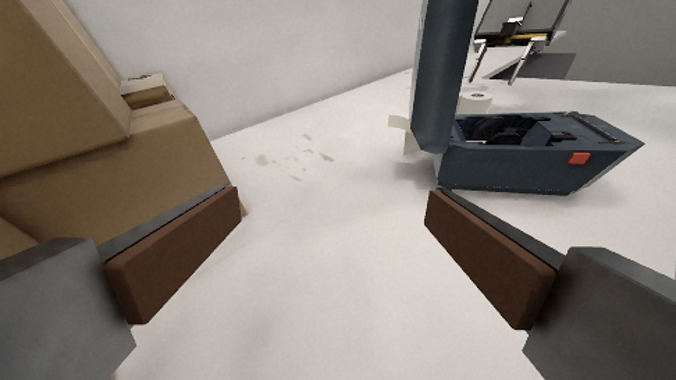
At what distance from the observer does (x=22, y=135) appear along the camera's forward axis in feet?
0.598

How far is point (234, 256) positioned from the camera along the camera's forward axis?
1.022ft

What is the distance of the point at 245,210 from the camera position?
381mm

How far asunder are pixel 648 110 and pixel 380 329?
33.28 inches

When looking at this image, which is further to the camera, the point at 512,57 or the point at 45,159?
the point at 512,57

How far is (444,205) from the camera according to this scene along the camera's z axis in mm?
70

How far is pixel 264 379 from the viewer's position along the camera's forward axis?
19.6 cm

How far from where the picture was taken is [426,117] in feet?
0.999

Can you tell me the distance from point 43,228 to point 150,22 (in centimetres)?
54.2

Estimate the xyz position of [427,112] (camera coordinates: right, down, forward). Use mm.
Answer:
(127, -111, 299)

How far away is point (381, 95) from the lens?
0.865 meters

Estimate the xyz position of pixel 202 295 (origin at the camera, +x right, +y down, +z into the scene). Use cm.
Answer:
(-17.9, 14.0, 26.9)

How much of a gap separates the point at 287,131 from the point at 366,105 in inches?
12.77

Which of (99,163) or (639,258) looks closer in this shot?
(99,163)

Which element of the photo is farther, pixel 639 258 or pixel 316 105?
pixel 316 105

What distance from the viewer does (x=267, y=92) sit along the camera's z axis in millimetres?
745

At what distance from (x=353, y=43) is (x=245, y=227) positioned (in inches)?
35.61
